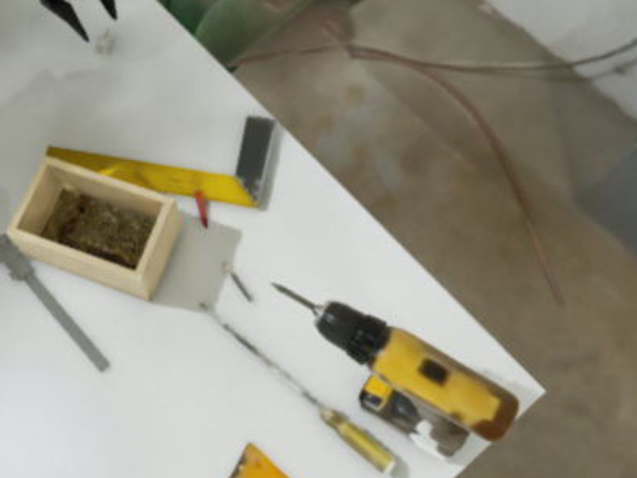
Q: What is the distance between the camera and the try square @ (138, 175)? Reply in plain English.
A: Maybe 107.1 cm.
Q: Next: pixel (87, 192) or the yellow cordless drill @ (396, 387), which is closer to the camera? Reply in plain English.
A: I'd say the yellow cordless drill @ (396, 387).
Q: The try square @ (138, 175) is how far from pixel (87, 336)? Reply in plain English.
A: Roughly 22.6 cm.
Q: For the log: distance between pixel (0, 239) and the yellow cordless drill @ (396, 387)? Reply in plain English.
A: 54.8 cm or so.
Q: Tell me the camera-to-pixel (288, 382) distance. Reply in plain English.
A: That's 98.9 cm.
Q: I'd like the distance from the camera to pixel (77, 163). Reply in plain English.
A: About 107.2 cm from the camera.
